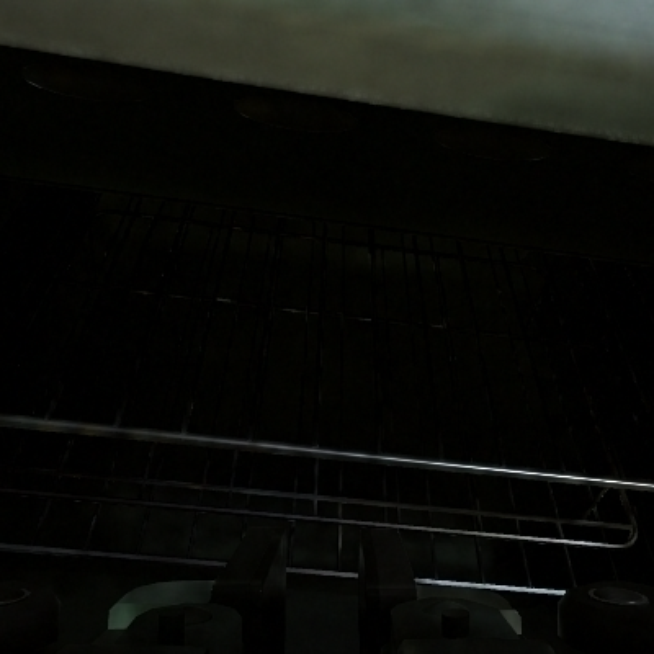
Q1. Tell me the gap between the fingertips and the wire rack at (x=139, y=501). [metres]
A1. Close to 0.215 m.

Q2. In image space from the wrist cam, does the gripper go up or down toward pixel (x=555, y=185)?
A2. It's up.

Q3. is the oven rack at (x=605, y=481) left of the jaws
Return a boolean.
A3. False

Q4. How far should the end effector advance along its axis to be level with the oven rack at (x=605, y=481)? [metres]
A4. Approximately 0.173 m.

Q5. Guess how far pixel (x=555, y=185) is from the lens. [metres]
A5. I'd estimate 0.178 m.

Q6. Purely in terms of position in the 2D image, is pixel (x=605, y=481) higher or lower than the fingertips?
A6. In the 2D image, pixel (x=605, y=481) appears higher than the fingertips.

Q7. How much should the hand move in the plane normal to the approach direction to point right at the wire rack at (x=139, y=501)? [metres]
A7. Shift 0.090 m to the left and 0.022 m down.

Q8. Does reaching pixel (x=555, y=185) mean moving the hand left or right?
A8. Right, as far as I can tell.

